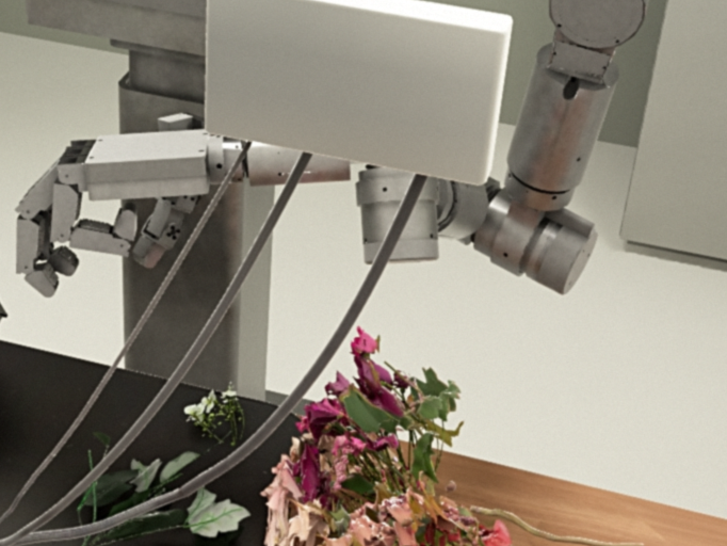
When you look at this picture and think about how far things are from the camera, which would you say is nearer, the flower bouquet @ 445,513 or the surface at 490,392? Use a full sentence. Looking at the flower bouquet @ 445,513 and the surface at 490,392, the camera sits closer to the flower bouquet @ 445,513.
When you look at this picture and think about how far things are from the camera, which would you say is nearer, the surface at 313,352 or the green leafy stem @ 206,515? Use a full sentence. Looking at the surface at 313,352 and the green leafy stem @ 206,515, the camera sits closer to the green leafy stem @ 206,515.
When you look at this picture and think about how far things are from the camera, which would you say is nearer, the surface at 107,431 or the surface at 108,292? Use a full sentence. Looking at the surface at 107,431 and the surface at 108,292, the camera sits closer to the surface at 107,431.
When you look at this picture and think about how far things are from the camera, which would you say is nearer, the surface at 451,295 or the surface at 622,491? Use a full sentence. Looking at the surface at 451,295 and the surface at 622,491, the camera sits closer to the surface at 622,491.
So how far away from us is the surface at 518,478 in this picture (centimetres)? Use a full sentence. The camera is separated from the surface at 518,478 by 145 centimeters.
